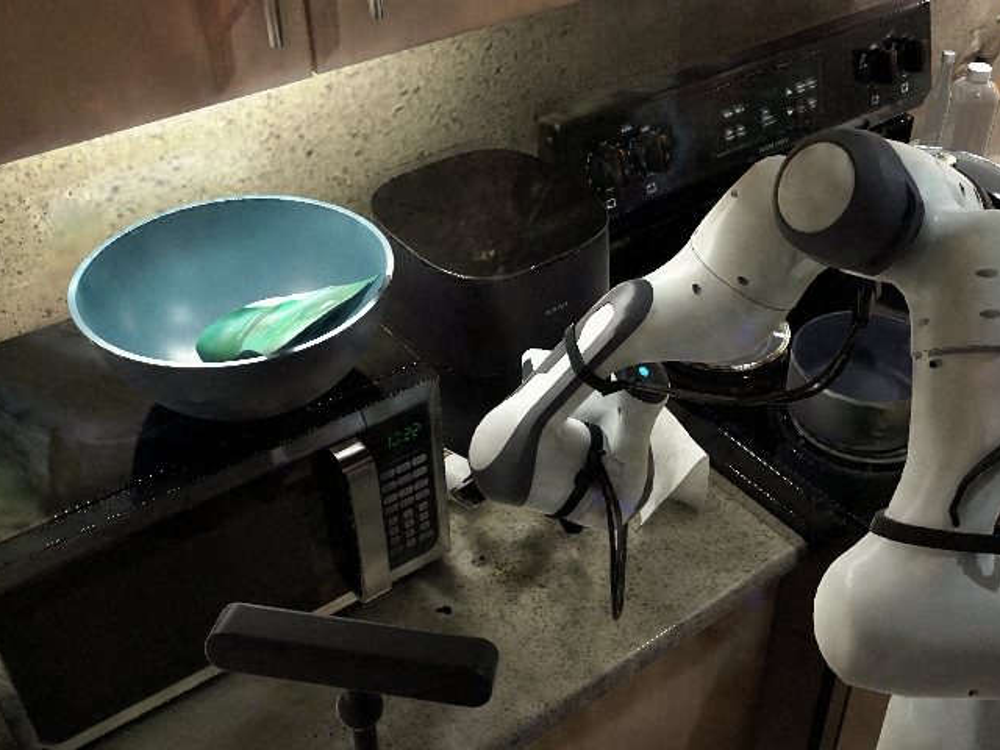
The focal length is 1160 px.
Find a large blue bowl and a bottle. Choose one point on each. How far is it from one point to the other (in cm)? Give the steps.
Large blue bowl: at (260, 253), depth ≈ 122.2 cm
Bottle: at (927, 138), depth ≈ 201.3 cm
Difference across the image ≈ 98.9 cm
Depth difference = 201.3 - 122.2 = 79.1 cm
Distance = sqrt(difference across the image^2 + depth difference^2) = sqrt(98.9^2 + 79.1^2) = 126.6 cm
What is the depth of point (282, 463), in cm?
109.2
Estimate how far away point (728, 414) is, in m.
1.485
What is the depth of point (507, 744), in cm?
116.5
